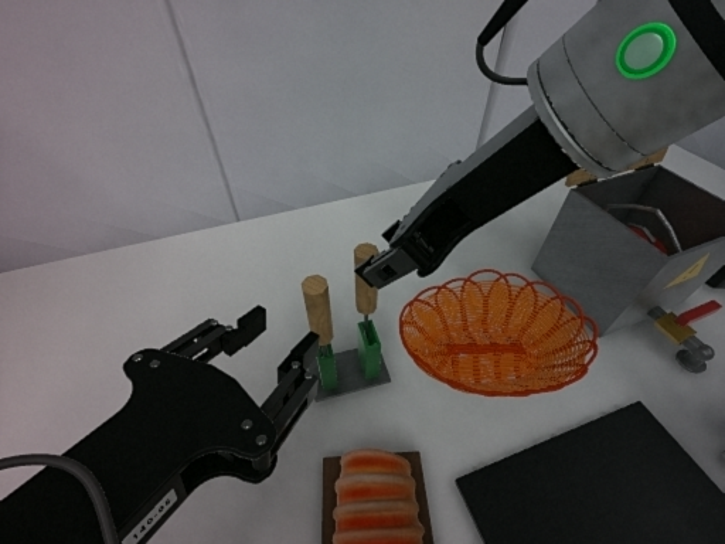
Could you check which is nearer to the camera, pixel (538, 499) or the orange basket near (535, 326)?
Pixel (538, 499).
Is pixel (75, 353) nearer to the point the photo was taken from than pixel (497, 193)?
No.
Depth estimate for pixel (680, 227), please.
15.6 in.
